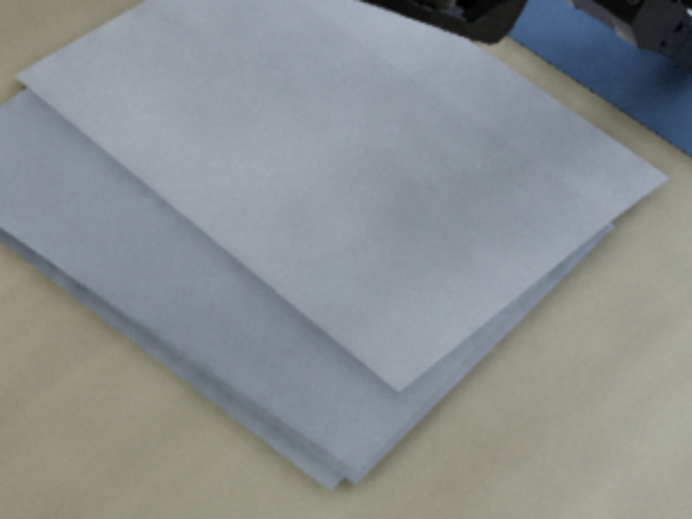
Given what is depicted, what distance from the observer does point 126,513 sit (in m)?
0.697

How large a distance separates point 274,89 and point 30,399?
231 mm

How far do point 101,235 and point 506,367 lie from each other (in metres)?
0.217

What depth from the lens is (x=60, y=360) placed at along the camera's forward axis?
29.58 inches

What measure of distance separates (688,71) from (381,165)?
18.8 centimetres

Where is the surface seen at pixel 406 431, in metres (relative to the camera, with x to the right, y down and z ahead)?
(0.028, 0.081, 0.722)

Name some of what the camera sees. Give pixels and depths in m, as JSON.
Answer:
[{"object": "white sheet", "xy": [335, 399], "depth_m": 0.731}]

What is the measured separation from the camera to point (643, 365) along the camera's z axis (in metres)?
0.752

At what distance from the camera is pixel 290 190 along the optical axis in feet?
2.674

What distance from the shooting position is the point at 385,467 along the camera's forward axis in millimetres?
713

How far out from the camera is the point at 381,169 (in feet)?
2.707

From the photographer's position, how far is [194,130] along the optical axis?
0.842 m

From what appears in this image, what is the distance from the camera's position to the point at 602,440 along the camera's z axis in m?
0.723

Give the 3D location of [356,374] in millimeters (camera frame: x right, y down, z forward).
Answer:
(5, 55, 741)

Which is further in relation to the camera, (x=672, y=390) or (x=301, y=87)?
(x=301, y=87)

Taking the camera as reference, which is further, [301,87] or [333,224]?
[301,87]

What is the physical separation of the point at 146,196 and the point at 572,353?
0.774 feet

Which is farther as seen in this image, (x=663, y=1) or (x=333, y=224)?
(x=333, y=224)
